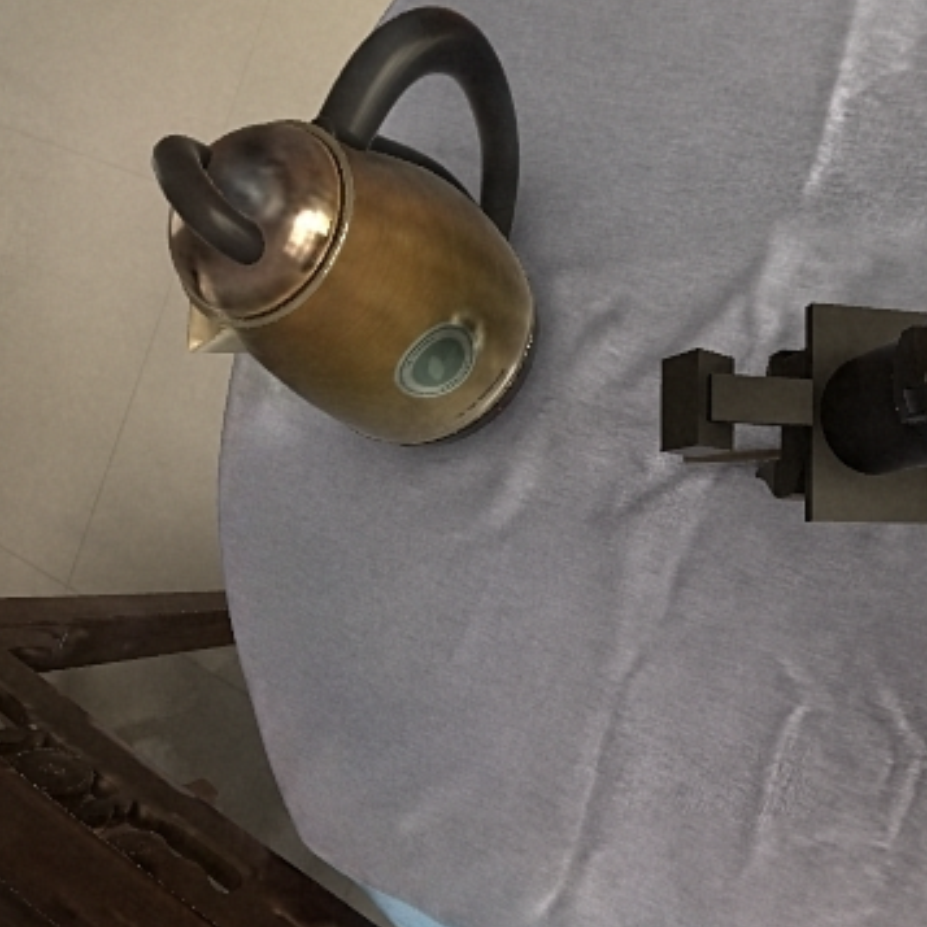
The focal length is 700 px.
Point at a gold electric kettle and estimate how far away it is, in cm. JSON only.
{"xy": [341, 214], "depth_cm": 31.9}
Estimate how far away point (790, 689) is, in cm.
44.2
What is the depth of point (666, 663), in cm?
46.5
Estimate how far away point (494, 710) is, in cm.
50.0
